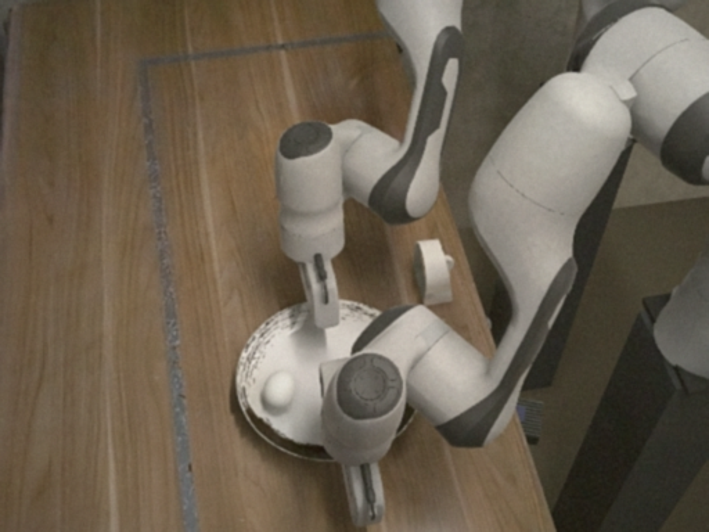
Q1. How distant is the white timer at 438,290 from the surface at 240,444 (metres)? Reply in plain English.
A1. About 0.37 metres apart.

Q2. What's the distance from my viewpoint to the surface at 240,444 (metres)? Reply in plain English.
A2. About 1.29 metres.

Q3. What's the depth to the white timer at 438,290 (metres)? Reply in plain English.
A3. It's roughly 1.41 metres from the lens.

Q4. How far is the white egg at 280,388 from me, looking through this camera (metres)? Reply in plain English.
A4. The camera is 1.26 metres from the white egg at 280,388.

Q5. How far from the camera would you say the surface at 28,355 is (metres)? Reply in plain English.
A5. It's about 1.37 metres away.

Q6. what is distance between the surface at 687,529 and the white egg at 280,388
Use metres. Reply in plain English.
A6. ~1.30 metres

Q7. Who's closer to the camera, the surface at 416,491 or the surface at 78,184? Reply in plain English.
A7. It's the surface at 416,491.

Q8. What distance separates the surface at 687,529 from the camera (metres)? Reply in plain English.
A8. I'd say 2.13 metres.

